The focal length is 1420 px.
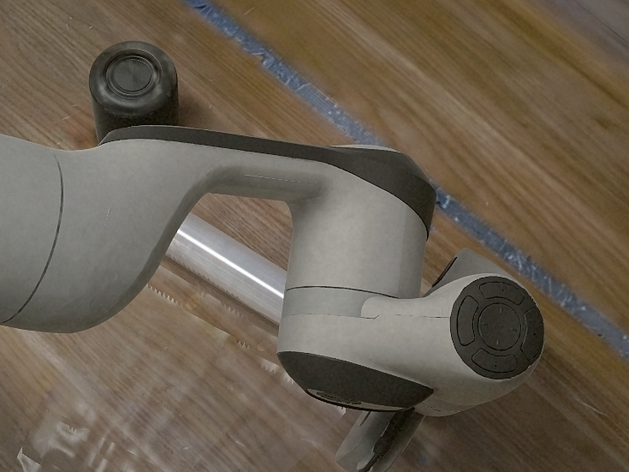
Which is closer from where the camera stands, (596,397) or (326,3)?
(596,397)

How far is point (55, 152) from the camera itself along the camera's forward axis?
0.842 meters

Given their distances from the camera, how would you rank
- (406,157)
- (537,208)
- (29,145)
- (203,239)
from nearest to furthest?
1. (29,145)
2. (406,157)
3. (203,239)
4. (537,208)

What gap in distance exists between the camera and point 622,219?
4.399ft

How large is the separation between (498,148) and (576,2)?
0.192 metres

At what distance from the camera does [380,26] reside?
1412mm

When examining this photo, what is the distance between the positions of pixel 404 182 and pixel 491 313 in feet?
0.368

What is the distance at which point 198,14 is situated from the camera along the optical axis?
1.404 meters

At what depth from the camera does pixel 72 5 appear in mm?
1399

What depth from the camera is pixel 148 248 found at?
2.794 feet

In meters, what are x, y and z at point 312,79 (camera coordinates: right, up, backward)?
(-0.002, 0.153, -1.382)

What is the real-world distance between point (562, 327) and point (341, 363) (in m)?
0.399

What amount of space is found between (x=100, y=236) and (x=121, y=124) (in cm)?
44.5

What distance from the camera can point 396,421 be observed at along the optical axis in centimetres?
107.6

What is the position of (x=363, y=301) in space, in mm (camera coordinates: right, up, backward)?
(33, -44, -958)

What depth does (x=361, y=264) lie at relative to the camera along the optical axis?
96.3cm

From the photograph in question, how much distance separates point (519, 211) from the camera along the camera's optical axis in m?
1.338

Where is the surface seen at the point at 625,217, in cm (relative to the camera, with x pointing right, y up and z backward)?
(29.5, 1.8, -134.2)

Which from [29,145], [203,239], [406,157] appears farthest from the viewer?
[203,239]

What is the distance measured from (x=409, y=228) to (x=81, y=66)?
510 millimetres

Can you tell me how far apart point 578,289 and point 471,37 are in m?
0.283

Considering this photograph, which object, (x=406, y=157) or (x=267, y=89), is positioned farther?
(x=267, y=89)
